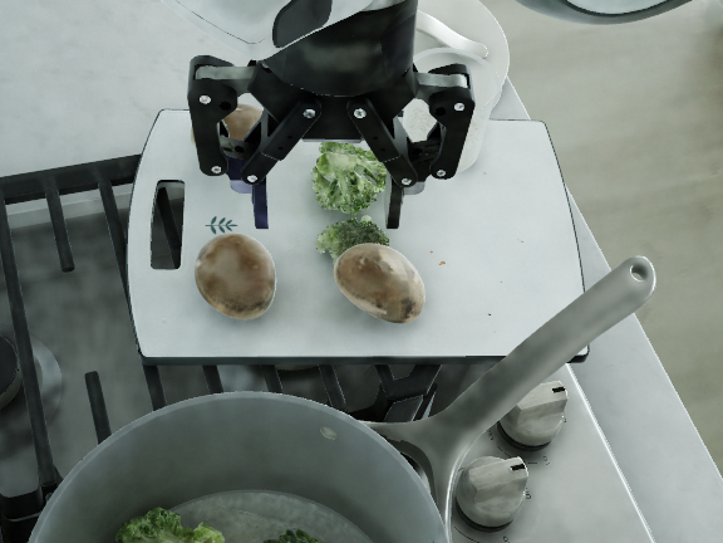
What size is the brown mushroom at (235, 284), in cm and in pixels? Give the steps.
Real span ≈ 5.4 cm
Endpoints: (235, 232), (235, 318)
Span in pixels = 318 − 232 = 86 px
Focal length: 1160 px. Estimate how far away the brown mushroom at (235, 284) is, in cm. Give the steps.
Depth = focal length × real span / span in pixels = 1160 × 5.4 / 86 = 72.8 cm
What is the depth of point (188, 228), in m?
0.782
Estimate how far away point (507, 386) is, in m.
0.620
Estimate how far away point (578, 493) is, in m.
0.757
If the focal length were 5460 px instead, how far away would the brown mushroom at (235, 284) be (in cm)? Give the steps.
Depth = focal length × real span / span in pixels = 5460 × 5.4 / 86 = 342.8 cm
